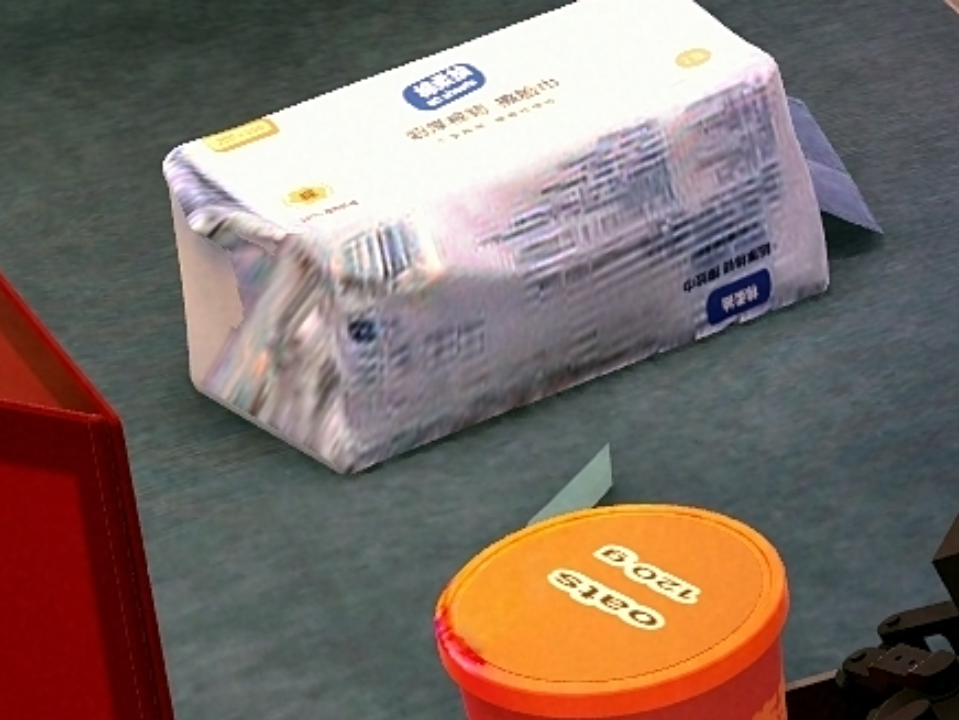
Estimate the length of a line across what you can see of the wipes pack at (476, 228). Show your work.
True span ≈ 23.9 cm
Edge pixels: (187, 340), (802, 102)
Apparent span = √((802 - 187)² + (340 - 102)²) = 659 px
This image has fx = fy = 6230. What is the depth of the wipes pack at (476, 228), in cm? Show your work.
Depth = focal length · true span / apparent span = 6230 · 23.9 / 659 = 225.9 cm
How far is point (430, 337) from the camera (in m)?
2.20
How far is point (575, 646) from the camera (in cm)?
183.8
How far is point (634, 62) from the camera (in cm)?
225.3
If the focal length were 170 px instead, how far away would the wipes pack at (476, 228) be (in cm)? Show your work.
Depth = focal length · true span / apparent span = 170 · 23.9 / 659 = 6.2 cm
